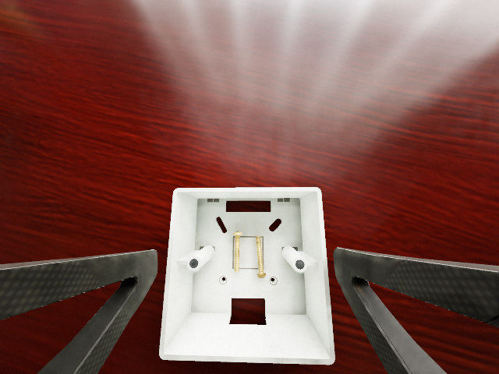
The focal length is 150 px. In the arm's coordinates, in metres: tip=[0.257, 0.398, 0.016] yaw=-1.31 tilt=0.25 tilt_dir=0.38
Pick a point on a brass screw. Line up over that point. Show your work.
Brass screw: pixel (260, 251)
Spot straight below the gripper: (248, 245)
Error right in the picture ~ 0.008 m
Error up in the picture ~ -0.003 m
Picture right, in the arm's axes = (cos(yaw), sin(yaw)) = (cos(-1.31), sin(-1.31)) = (0.258, -0.966)
Picture up, in the arm's axes = (-sin(yaw), cos(yaw)) = (0.966, 0.258)
Move = error right * picture right + error up * picture up = 0.008 * (0.258, -0.966) + (-0.003) * (0.966, 0.258) = (-0.001, -0.009) m
Goal = tip + move = (0.257, 0.398) + (-0.001, -0.009) = (0.256, 0.389) m
Length of the move = sqrt((-0.001)**2 + (-0.009)**2) = 0.009 m
Lined up already (within 0.02 m)? 0.009 < 0.02, so yes
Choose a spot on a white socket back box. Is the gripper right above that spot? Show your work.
White socket back box: pixel (295, 254)
Spot straight below the gripper: (248, 245)
Error right in the picture ~ 0.030 m
Error up in the picture ~ -0.001 m
Picture right, in the arm's axes = (cos(yaw), sin(yaw)) = (cos(-1.31), sin(-1.31)) = (0.258, -0.966)
Picture up, in the arm's axes = (-sin(yaw), cos(yaw)) = (0.966, 0.258)
Move = error right * picture right + error up * picture up = 0.030 * (0.258, -0.966) + (-0.001) * (0.966, 0.258) = (0.007, -0.029) m
Goal = tip + move = (0.257, 0.398) + (0.007, -0.029) = (0.264, 0.369) m
Length of the move = sqrt(0.007**2 + (-0.029)**2) = 0.030 m
Lined up (within 0.02 m)? 0.030 >= 0.02, so no
